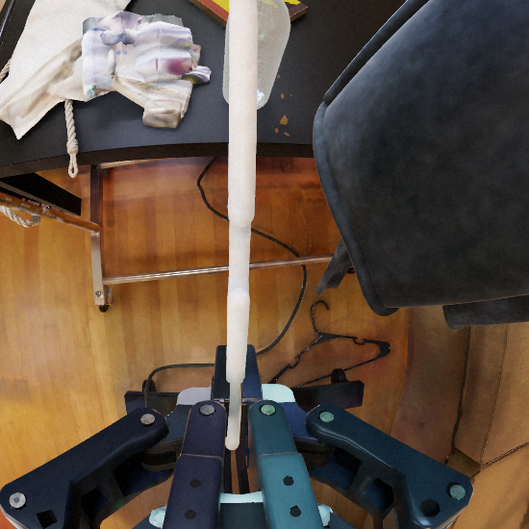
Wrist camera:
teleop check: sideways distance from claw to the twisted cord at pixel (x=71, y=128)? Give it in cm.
20.9 left
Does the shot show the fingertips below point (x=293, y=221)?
yes
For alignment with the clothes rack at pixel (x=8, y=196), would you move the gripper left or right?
left
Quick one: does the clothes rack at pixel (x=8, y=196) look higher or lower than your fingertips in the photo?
higher
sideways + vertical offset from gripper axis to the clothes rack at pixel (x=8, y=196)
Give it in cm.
28.9 left; 7.0 up
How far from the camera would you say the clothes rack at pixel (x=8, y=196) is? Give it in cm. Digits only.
32.8
